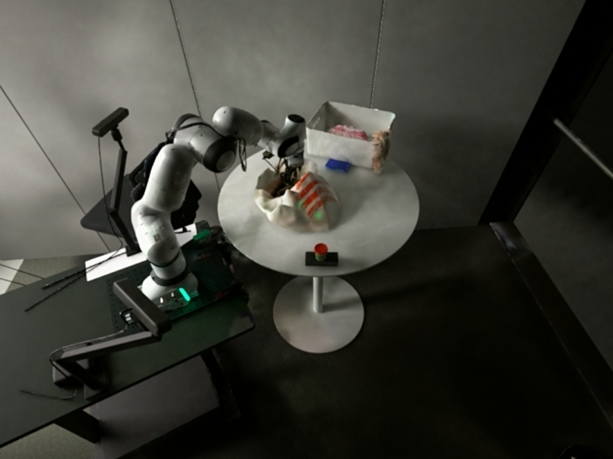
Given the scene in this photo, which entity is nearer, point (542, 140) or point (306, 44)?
point (306, 44)

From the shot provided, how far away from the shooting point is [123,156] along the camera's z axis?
4.407 feet

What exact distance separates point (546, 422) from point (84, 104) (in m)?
3.048

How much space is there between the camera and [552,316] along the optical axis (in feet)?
7.911

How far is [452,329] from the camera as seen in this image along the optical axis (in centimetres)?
236.9

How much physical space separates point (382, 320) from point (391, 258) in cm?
54.0

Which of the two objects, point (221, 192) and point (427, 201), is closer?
point (221, 192)

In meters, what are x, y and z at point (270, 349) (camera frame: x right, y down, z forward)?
(-0.238, 0.768, 2.278)

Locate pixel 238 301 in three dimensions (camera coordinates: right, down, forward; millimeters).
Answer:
(-260, 270, 1336)

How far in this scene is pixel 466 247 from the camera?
111.21 inches

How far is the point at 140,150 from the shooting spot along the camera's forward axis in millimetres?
2162

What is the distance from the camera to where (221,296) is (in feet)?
4.358

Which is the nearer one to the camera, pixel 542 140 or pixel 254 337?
pixel 254 337

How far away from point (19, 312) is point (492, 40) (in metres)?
2.490

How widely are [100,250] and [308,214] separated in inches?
84.10

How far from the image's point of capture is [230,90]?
194.2 centimetres

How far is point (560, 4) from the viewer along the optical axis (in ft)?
5.906
